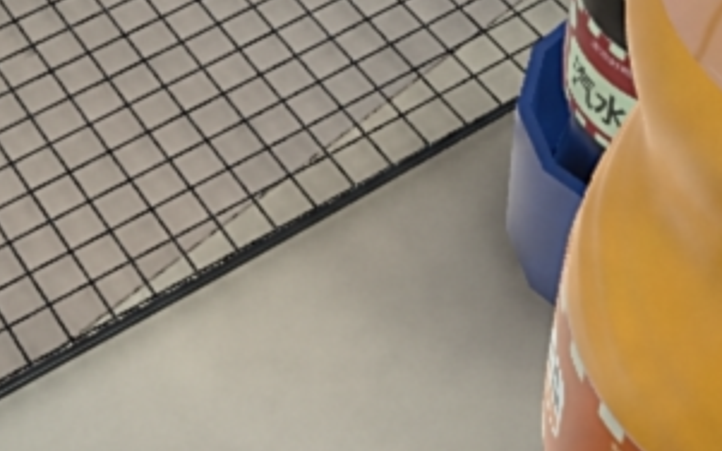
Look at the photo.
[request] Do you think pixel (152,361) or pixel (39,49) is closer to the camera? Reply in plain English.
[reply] The closer one is pixel (152,361).
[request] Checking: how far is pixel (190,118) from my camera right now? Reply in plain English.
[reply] The depth is 42.2 centimeters.
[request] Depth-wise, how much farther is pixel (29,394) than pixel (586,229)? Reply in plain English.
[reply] I'd say 21.8 centimeters.
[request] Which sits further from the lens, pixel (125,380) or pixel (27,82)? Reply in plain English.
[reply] Probably pixel (27,82).
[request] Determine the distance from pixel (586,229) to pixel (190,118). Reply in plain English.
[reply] Around 27.8 centimeters, point to point.
